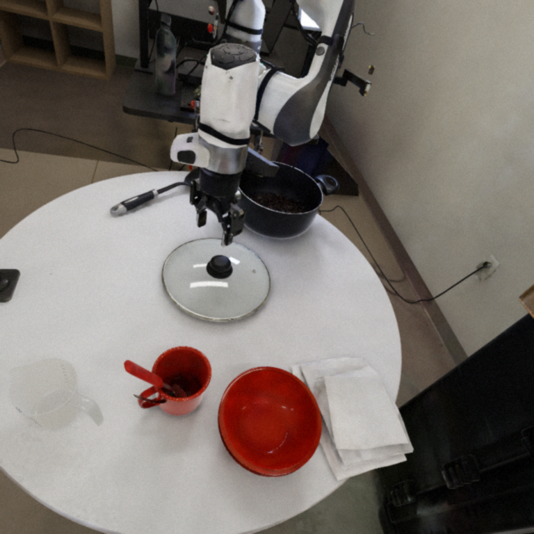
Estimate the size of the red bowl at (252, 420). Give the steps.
True size ≈ 16.1 cm
Edges: (270, 366), (270, 474)
Apparent size = 474 - 366 = 108 px
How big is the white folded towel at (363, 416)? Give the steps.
True size ≈ 13.4 cm
Edges: (351, 372), (372, 447)
Apparent size = sqrt((372 - 351)^2 + (447 - 372)^2) = 78 px
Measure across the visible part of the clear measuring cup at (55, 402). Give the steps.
True size ≈ 10.3 cm
Edges: (52, 358), (57, 428)
Apparent size = sqrt((57 - 52)^2 + (428 - 358)^2) = 70 px
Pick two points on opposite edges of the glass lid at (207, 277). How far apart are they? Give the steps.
True size ≈ 24.6 cm
Edges: (162, 267), (269, 292)
Apparent size = sqrt((269 - 162)^2 + (292 - 267)^2) = 110 px
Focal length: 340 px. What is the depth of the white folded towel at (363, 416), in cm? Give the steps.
Depth = focal length * true size / apparent size = 340 * 13.4 / 78 = 58.4 cm
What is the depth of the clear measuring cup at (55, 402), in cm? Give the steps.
Depth = focal length * true size / apparent size = 340 * 10.3 / 70 = 50.0 cm
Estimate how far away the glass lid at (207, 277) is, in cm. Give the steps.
Depth = focal length * true size / apparent size = 340 * 24.6 / 110 = 76.0 cm
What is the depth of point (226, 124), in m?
0.523
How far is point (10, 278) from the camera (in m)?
0.653
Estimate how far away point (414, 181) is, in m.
2.088
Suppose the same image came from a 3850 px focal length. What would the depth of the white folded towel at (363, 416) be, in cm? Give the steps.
Depth = focal length * true size / apparent size = 3850 * 13.4 / 78 = 661.4 cm
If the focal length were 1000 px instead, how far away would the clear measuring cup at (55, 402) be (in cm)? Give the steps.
Depth = focal length * true size / apparent size = 1000 * 10.3 / 70 = 147.1 cm
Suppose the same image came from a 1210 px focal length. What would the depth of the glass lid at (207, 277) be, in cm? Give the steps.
Depth = focal length * true size / apparent size = 1210 * 24.6 / 110 = 270.6 cm
